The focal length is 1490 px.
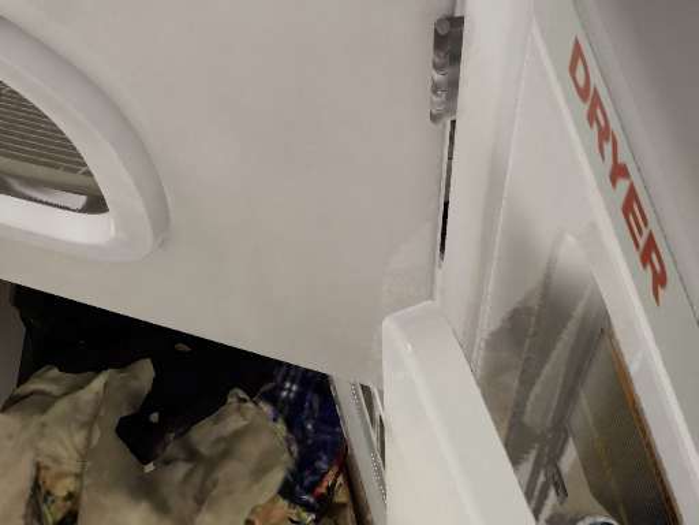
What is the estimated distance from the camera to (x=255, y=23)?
48.7cm

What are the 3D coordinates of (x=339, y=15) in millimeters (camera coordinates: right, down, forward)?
(-3, -77, 465)

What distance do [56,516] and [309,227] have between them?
150.8 centimetres

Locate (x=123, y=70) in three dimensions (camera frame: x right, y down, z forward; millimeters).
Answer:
(-84, -71, 550)

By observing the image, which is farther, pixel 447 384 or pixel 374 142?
pixel 374 142

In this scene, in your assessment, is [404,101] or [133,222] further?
[133,222]

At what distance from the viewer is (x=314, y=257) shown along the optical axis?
0.668 metres

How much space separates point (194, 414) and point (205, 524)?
152 mm

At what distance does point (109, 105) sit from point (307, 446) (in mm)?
1467

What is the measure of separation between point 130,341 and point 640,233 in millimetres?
1812

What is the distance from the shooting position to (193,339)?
2083 mm

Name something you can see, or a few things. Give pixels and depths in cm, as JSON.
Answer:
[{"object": "crumpled cloth", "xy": [51, 477], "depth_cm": 205.9}]

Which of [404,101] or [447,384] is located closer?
[447,384]

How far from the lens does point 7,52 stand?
543 millimetres

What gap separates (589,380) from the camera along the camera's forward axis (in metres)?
0.465

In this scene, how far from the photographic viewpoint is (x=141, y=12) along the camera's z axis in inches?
19.85

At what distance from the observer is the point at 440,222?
606mm

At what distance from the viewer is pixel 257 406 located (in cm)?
202.8
